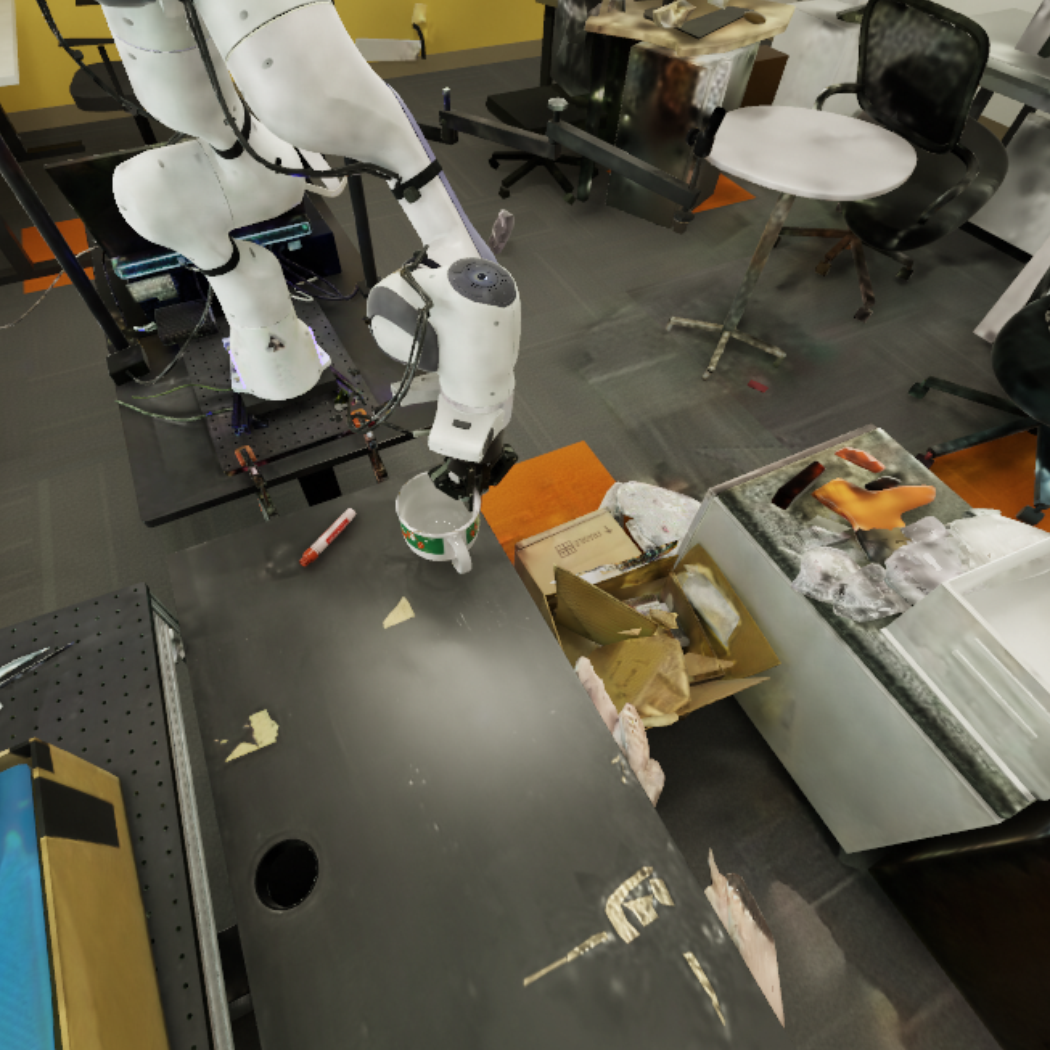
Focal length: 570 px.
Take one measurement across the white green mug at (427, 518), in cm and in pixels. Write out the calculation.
Actual size: about 11.9 cm
Endpoints: (395, 510), (477, 532)
Size in pixels = sqrt((477 - 395)^2 + (532 - 510)^2) = 85 px
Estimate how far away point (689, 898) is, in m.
0.67
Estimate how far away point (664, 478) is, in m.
2.02
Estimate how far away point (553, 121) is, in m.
0.84
